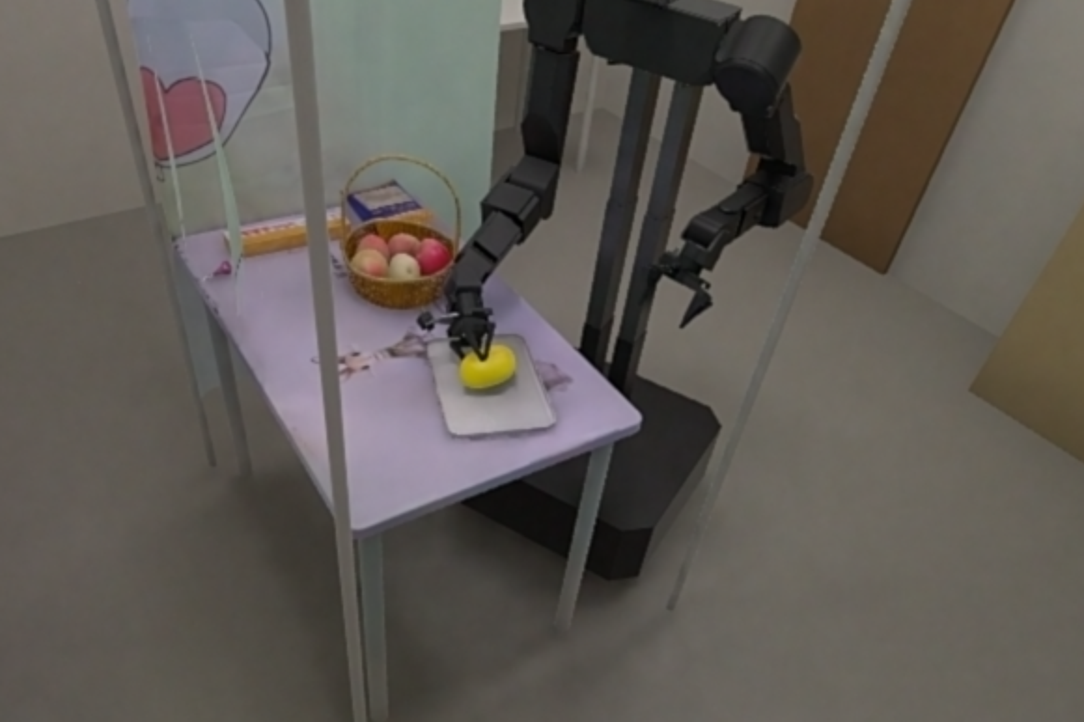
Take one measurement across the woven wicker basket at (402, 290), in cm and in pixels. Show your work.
True span ≈ 31.2 cm
Opposite edges: (400, 154), (400, 309)
Span in pixels = 309 - 154 = 155 px
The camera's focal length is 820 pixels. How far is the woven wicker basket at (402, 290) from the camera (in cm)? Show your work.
Distance = focal length × true span / span in pixels = 820 × 31.2 / 155 = 165.1 cm
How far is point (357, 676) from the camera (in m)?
1.584
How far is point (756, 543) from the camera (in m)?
2.429
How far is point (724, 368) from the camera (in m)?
3.022
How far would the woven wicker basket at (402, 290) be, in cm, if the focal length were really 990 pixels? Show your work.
Distance = focal length × true span / span in pixels = 990 × 31.2 / 155 = 199.3 cm
